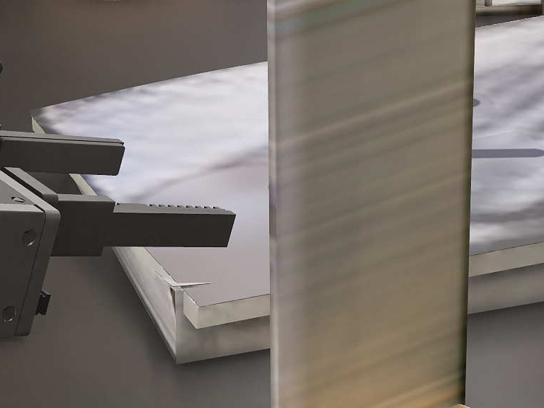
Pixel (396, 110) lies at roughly 106.7cm from the camera.
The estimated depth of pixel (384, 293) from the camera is 110.0cm.
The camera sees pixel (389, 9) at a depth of 104.5cm.
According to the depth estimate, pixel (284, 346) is 107.7cm from the camera.
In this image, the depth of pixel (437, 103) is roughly 107.8cm.
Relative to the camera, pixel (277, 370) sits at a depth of 108.0cm.
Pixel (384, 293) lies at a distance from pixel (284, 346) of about 4.9cm.
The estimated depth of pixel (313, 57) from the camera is 103.2cm.
